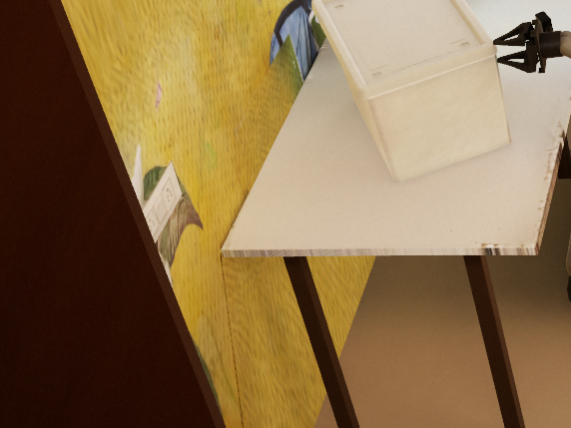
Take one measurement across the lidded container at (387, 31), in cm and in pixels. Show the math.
Actual span ≈ 32.1 cm
Edges: (333, 50), (467, 5)
Span in pixels = √((467 − 333)² + (50 − 5)²) = 141 px
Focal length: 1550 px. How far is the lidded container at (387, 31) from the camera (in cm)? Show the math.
Depth = focal length × actual span ÷ span in pixels = 1550 × 32.1 ÷ 141 = 352.9 cm
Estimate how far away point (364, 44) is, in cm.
348.1
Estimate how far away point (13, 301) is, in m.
1.97
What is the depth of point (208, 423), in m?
2.29
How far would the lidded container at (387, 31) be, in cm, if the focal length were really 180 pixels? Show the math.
Depth = focal length × actual span ÷ span in pixels = 180 × 32.1 ÷ 141 = 41.0 cm
